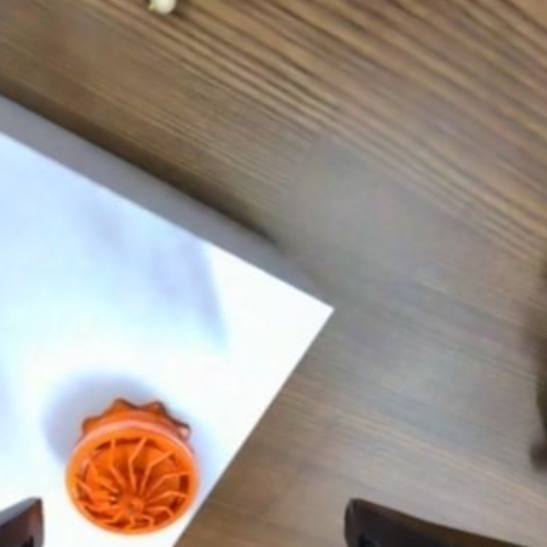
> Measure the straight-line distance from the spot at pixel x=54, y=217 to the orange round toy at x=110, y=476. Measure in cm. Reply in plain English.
It comes to 9.9 cm.
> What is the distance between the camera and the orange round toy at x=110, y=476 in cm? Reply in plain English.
18.9 cm or so.
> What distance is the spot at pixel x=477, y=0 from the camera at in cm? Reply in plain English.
Somewhere near 28.5 cm.
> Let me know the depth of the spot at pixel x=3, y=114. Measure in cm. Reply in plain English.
20.1 cm from the camera.
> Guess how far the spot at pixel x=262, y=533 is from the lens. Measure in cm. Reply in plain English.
I'd estimate 35.8 cm.
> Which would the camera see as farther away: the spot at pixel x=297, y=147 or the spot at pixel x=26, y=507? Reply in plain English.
My answer is the spot at pixel x=297, y=147.
